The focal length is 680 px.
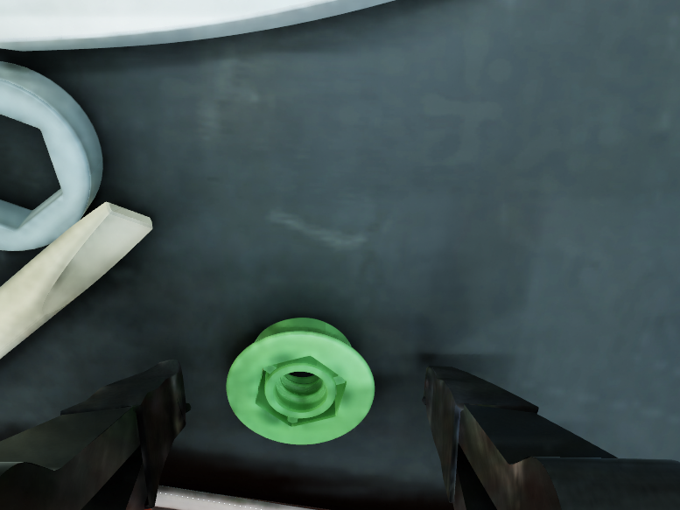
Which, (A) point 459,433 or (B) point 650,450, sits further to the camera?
(B) point 650,450

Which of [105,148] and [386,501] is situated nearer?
[105,148]

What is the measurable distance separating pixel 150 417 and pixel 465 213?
0.079 m

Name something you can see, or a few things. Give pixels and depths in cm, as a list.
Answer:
- green ring shaped toy (347, 376): 15.5 cm

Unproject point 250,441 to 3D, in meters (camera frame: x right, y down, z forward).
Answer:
(-0.024, 0.050, 0.186)

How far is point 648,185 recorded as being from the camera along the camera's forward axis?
0.481ft

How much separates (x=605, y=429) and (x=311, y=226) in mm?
100

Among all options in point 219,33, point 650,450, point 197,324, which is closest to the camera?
point 219,33

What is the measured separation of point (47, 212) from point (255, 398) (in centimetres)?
6.2

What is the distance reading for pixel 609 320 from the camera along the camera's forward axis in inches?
6.52

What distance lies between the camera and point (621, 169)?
144mm

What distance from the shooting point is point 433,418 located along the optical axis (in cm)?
15.4

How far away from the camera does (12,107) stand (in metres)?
0.124

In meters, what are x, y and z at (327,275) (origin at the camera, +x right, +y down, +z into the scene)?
(-0.003, 0.005, 0.158)

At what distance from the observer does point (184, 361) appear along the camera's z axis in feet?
0.560

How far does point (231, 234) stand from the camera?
152 millimetres

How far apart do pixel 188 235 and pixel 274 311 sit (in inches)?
1.10

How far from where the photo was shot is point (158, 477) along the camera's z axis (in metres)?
0.146
